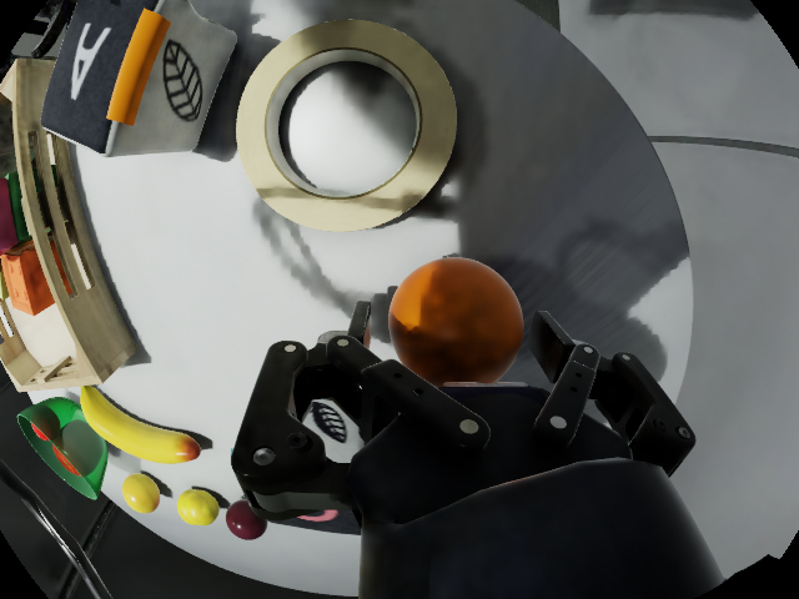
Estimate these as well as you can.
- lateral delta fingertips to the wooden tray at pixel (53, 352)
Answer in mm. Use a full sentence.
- Compared with the fingertips, the wooden tray at pixel (53, 352) sits off to the side by 442 mm left.
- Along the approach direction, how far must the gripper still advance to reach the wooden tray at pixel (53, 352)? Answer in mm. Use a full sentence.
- The gripper's remaining advance to be level with the wooden tray at pixel (53, 352) is 19 mm.
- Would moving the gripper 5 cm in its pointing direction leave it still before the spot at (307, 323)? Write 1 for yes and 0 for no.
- 0
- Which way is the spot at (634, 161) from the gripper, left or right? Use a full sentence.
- Horizontally, the spot at (634, 161) is offset from the gripper to the right.
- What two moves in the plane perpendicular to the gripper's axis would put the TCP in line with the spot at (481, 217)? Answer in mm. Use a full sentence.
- Aligning the claw with the spot at (481, 217) in the gripper's frame takes 19 mm right and 48 mm up.
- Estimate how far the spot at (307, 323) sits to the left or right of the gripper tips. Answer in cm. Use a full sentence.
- In the left-right direction, the spot at (307, 323) is displaced from the claw by 9 cm left.
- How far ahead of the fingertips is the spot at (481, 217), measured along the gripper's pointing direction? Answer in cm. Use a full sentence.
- The spot at (481, 217) lies ahead of the gripper tips, along the gripper axis, by 2 cm.
